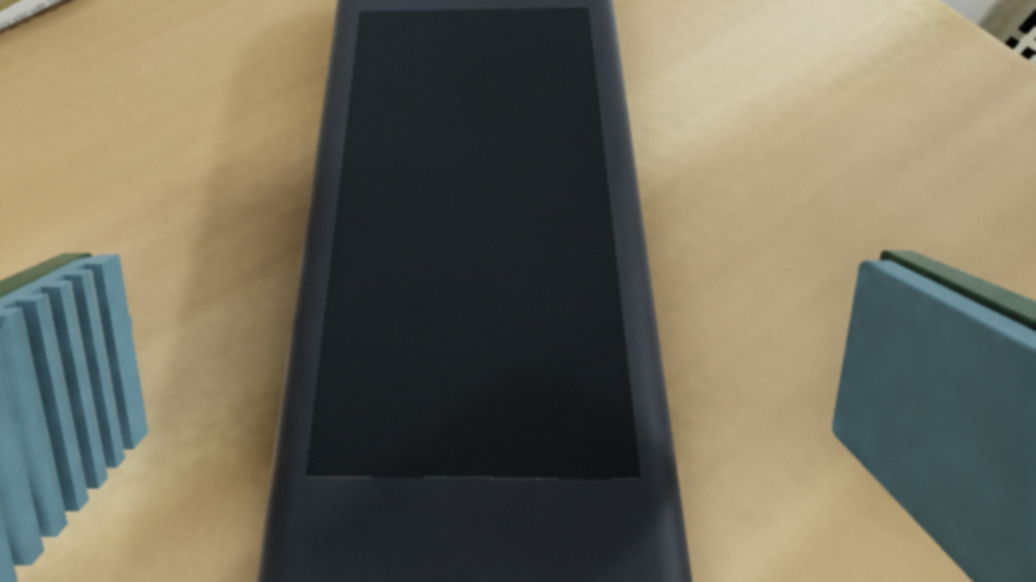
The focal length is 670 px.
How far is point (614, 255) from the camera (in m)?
0.11
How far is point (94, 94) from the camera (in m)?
0.17
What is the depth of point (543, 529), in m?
0.09
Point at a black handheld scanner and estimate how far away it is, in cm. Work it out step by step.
Location: (403, 430)
Edge pixels: (292, 313), (655, 313)
Span in the image = 655 - 292 = 363 px
Physical span ≈ 5.9 cm
Distance from the camera = focal length × physical span / span in the image = 670 × 5.9 / 363 = 10.9 cm
